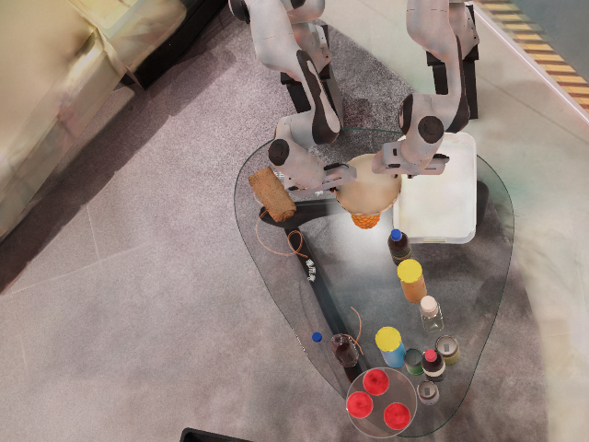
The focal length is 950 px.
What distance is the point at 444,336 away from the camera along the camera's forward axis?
2701 mm

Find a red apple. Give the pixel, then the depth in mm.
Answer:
(378, 385), 2727 mm

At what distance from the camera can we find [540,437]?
119.42 inches

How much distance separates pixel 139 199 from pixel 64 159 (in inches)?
15.08

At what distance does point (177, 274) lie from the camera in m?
3.502

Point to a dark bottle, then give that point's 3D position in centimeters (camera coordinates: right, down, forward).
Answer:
(402, 247), at (31.5, 7.7, 276.9)

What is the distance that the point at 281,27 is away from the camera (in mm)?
2524

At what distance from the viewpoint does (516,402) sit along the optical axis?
3.089 metres

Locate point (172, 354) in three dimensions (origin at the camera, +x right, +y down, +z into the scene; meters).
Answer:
(-0.435, 0.475, 3.389)

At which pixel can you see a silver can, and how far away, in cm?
[428, 391], 267.7 cm

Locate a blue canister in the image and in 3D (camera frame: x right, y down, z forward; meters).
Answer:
(383, 338), at (0.248, 0.327, 2.648)

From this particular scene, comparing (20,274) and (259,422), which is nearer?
(259,422)

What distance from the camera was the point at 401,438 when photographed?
3119 mm

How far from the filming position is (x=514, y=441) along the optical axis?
304.5 centimetres

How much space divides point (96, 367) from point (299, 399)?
0.762 metres

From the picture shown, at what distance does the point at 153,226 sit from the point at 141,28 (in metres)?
0.789

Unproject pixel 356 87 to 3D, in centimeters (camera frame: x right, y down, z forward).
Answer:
(23.9, -51.5, 364.9)

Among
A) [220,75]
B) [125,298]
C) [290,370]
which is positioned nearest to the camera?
[290,370]

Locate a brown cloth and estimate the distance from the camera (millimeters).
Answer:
[280,198], 3052 millimeters

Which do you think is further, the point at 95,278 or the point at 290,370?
the point at 95,278

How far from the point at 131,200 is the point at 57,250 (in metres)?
0.341

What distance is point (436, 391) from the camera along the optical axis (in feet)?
8.792
